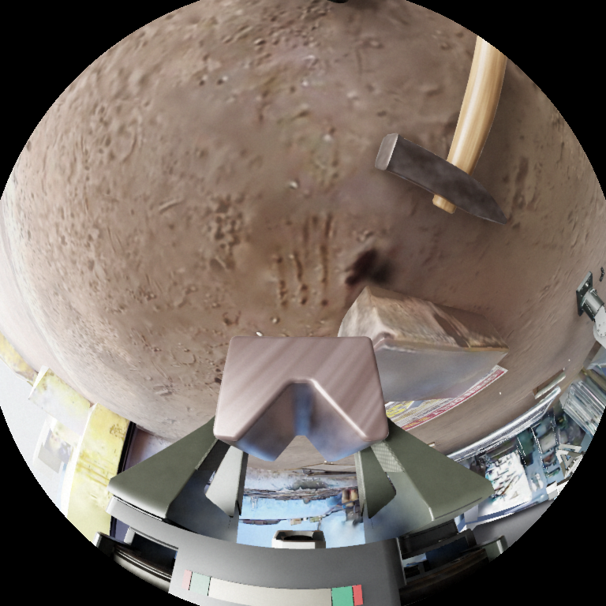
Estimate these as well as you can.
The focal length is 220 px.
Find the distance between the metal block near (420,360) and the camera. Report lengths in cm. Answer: 19.9
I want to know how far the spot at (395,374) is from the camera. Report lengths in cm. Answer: 21.5
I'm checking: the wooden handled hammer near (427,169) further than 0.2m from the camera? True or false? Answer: False.
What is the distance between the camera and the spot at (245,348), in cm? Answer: 7.4
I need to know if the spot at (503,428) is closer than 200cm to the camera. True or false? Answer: True.
